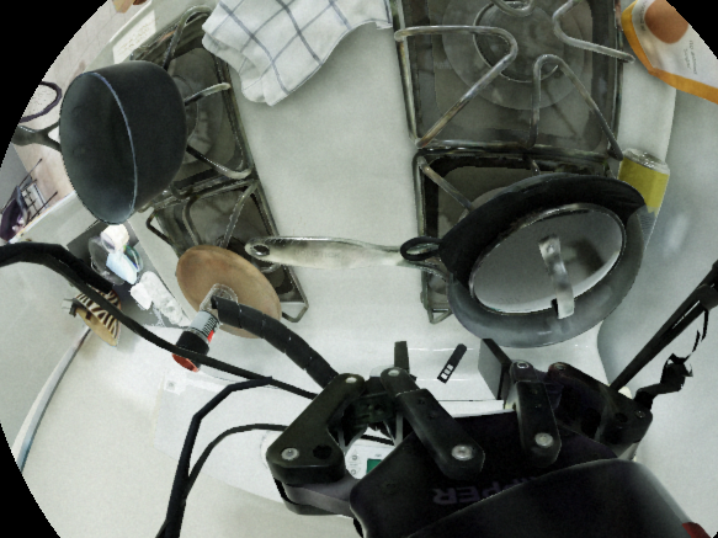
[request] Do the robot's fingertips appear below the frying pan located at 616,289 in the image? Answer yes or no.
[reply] Yes.
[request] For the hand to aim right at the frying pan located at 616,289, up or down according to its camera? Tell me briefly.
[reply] Looks like up.
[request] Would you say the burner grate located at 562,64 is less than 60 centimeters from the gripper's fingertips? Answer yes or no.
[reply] yes
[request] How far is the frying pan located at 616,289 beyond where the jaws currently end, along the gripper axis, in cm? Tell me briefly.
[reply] The frying pan located at 616,289: 7.8 centimeters.
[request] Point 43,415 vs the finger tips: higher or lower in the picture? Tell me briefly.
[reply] In the picture, point 43,415 appears lower than the finger tips.
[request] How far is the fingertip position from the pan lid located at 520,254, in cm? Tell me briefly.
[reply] 10.5 centimeters away.
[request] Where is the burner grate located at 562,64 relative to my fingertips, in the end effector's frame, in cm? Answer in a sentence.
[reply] Shift 10.2 centimeters to the right, 21.7 centimeters up and 1.8 centimeters forward.
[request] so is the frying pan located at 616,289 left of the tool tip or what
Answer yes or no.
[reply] no
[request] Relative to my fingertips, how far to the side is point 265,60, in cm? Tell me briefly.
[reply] Around 14.3 centimeters to the left.
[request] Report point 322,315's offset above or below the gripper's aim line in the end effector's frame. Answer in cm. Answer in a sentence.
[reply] The up/down offset of point 322,315 from the tool axis, in the gripper's frame, is 5.4 centimeters down.
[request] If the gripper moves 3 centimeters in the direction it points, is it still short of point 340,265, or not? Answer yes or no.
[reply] yes
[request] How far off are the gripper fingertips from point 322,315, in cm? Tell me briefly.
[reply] Around 29.1 centimeters, I'd say.
